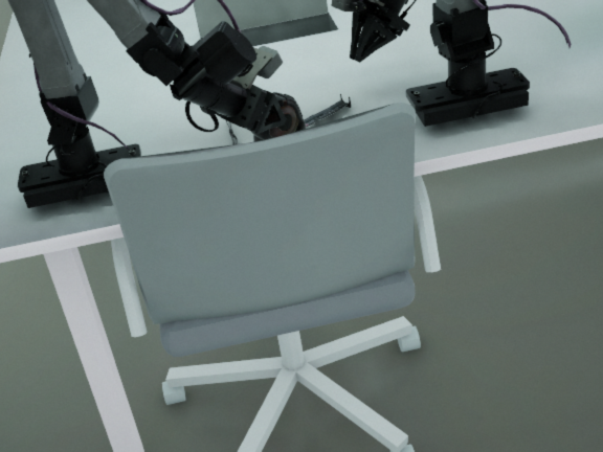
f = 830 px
How far is it from the spot at pixel <417, 78> over to the chair at pixel <254, 275> in centimetres?
50
How far is it from the spot at pixel <314, 304> over to the spot at pixel <294, 229> in centimetres?
22
How far is it from the spot at pixel <567, 30> over to the spot at pixel <173, 139> in centimetres?
80
How far is it from the spot at pixel <235, 341> over to the spot at pixel <418, 83> in centimetres?
58
